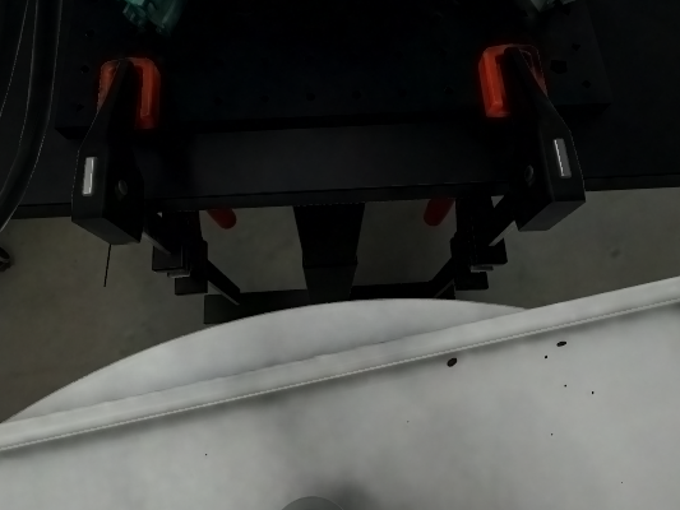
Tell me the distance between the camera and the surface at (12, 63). About 75 mm
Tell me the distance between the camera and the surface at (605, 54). About 238 mm
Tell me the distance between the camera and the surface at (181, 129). About 211 mm
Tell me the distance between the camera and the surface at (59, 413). About 194 mm
